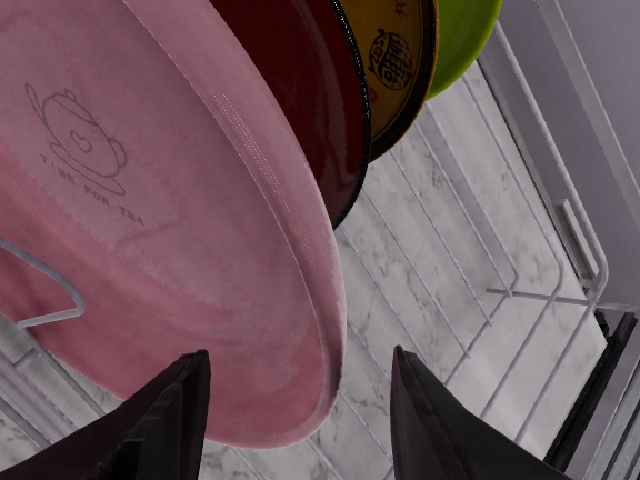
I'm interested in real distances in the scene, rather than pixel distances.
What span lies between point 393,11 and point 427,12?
23mm

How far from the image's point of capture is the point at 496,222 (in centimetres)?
47.2

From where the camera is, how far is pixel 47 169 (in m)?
0.206

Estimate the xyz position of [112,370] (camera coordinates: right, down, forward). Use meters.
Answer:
(-0.078, 0.049, 0.244)

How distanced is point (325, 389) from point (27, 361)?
156 millimetres

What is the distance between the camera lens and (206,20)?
10.2 cm

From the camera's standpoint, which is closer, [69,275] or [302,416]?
[302,416]

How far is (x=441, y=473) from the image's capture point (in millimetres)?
86

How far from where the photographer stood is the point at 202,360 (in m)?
0.139

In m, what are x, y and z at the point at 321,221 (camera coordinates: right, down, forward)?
(0.000, -0.003, 0.118)

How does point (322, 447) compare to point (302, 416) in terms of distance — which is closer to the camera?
point (302, 416)

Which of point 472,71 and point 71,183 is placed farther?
point 472,71

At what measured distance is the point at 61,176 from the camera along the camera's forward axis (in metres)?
0.204

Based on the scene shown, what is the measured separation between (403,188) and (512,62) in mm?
104

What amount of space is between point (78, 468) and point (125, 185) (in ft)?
0.372

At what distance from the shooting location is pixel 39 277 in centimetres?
25.3

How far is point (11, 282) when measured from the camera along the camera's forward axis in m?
0.252
